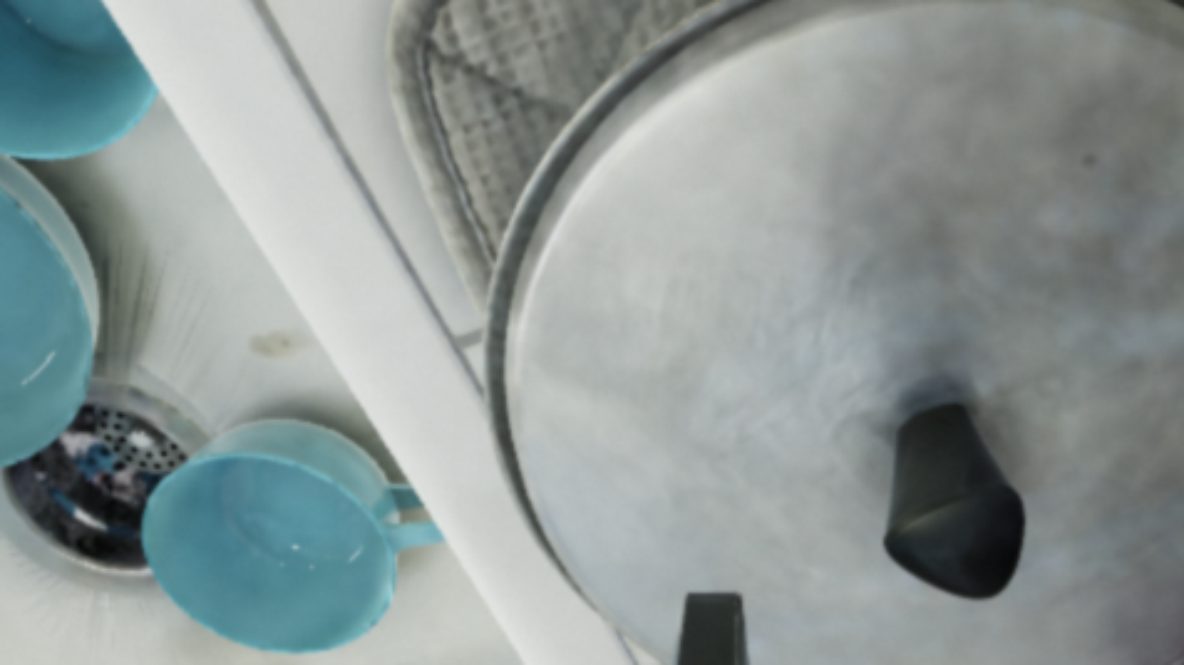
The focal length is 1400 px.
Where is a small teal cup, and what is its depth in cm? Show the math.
Pixel: (286, 522)
Endpoints: (188, 459), (382, 617)
Size in the image = √((382 - 188)² + (617 - 459)²) = 250 px
Physical size ≈ 9.9 cm
Distance from the camera = focal length × physical size / size in the image = 1400 × 9.9 / 250 = 55.4 cm
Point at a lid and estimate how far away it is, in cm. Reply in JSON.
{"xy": [991, 259], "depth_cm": 22.9}
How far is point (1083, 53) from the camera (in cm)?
21.3
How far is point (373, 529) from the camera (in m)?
0.60
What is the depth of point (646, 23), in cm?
27.8
